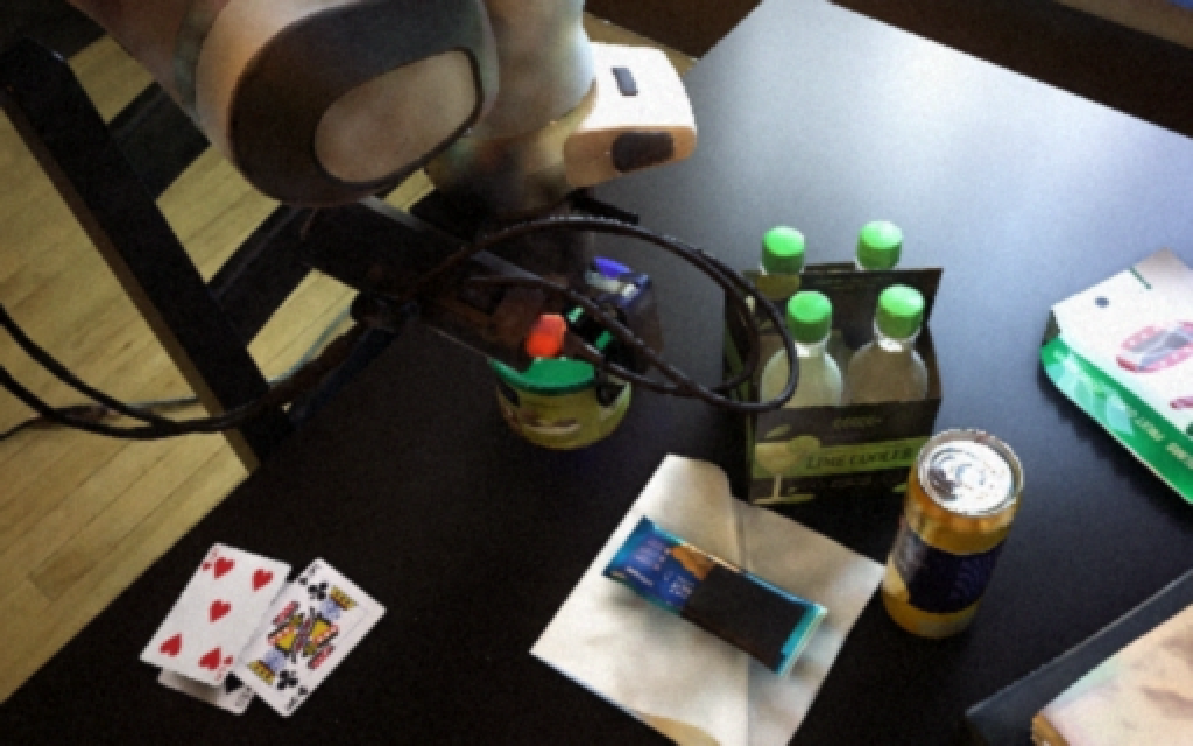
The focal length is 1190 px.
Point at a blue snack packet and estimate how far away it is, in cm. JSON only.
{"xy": [777, 628], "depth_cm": 70.5}
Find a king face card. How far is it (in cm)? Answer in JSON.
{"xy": [294, 658], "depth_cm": 73.8}
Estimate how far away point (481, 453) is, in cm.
82.5
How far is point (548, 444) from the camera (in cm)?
73.0
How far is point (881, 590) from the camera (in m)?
0.73
